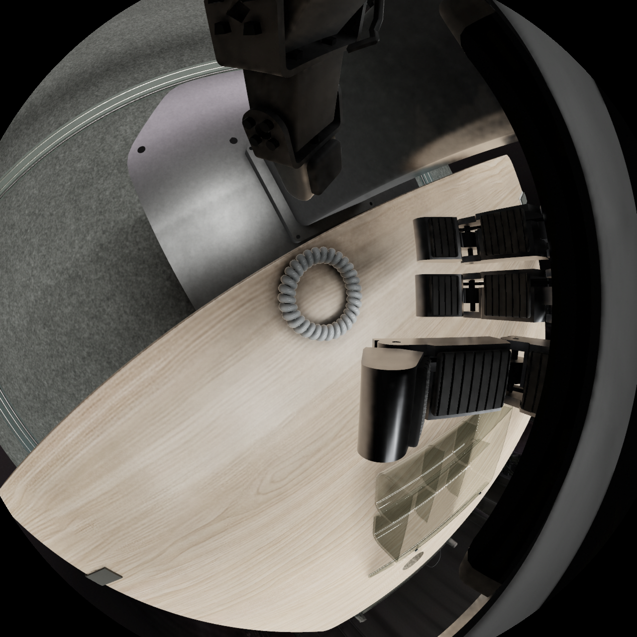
the coiled hair tie seen at x=305, y=327 depth value (centimeters) ... 13.3
the clear plastic compartment organizer seen at x=424, y=491 observed depth (centimeters) ... 19.9
depth to pixel x=294, y=579 (centimeters) ... 16.0
camera range to pixel x=337, y=352 (centimeters) ... 15.5
line length the coiled hair tie seen at x=305, y=327 to the clear plastic compartment organizer seen at x=424, y=491 (centimeters) ... 21.7
pixel x=56, y=271 z-depth (centimeters) ... 44.4
